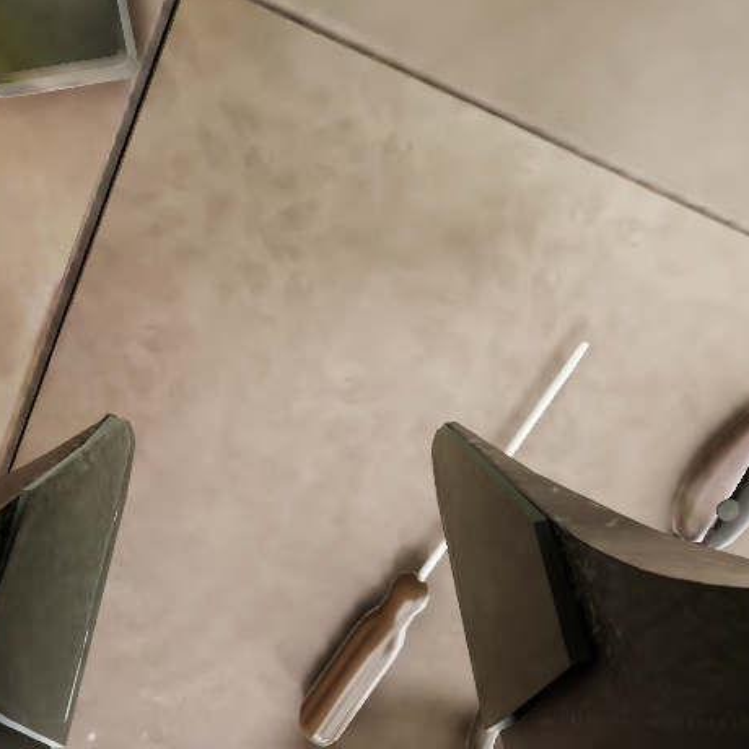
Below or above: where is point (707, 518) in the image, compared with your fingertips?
Point (707, 518) appears below the fingertips in the image.
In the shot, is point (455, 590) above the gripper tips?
No.
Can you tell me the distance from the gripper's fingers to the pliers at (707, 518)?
Something like 167 millimetres.
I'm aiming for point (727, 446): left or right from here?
From what I can see, right.
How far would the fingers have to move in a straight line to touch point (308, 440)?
Estimated at 71 millimetres.
